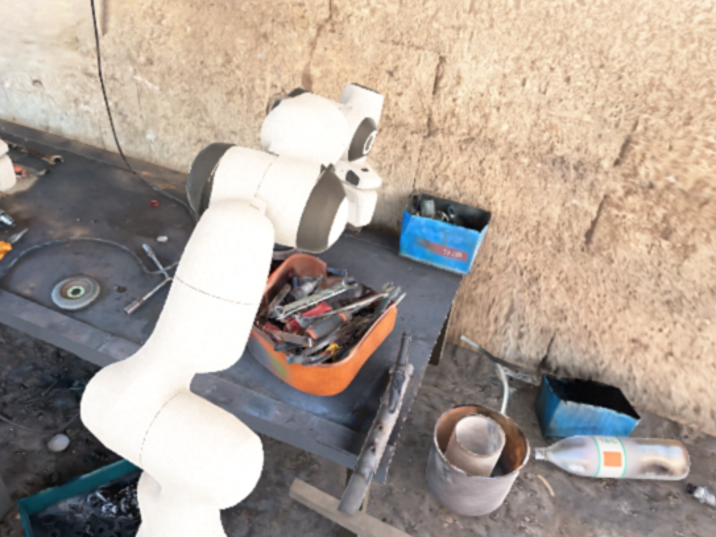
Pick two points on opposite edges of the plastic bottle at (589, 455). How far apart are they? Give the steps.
True size ≈ 34.7 cm
Opposite edges: (532, 453), (689, 459)
Size in the image = √((689 - 532)² + (459 - 453)²) = 157 px
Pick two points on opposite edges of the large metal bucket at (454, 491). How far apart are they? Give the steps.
True size ≈ 24.4 cm
Opposite edges: (443, 505), (499, 411)
Size in the image = √((499 - 443)² + (505 - 411)²) = 109 px
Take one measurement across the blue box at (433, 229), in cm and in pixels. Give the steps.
True size ≈ 18.5 cm
Opposite edges: (402, 220), (479, 244)
Size in the image = √((479 - 402)² + (244 - 220)²) = 81 px
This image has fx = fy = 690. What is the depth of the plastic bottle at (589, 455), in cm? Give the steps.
Depth = focal length · true size / size in the image = 690 · 34.7 / 157 = 152.5 cm
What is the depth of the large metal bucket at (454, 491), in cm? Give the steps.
Depth = focal length · true size / size in the image = 690 · 24.4 / 109 = 154.5 cm
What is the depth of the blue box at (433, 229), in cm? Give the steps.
Depth = focal length · true size / size in the image = 690 · 18.5 / 81 = 157.6 cm
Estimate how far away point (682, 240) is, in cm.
147.7
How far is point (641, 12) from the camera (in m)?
1.28
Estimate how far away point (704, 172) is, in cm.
138.2
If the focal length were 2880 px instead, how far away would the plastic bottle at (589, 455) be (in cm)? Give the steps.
Depth = focal length · true size / size in the image = 2880 · 34.7 / 157 = 636.5 cm
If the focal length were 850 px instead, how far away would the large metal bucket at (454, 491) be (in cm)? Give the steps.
Depth = focal length · true size / size in the image = 850 · 24.4 / 109 = 190.3 cm
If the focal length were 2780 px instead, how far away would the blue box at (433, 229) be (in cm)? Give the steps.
Depth = focal length · true size / size in the image = 2780 · 18.5 / 81 = 634.9 cm
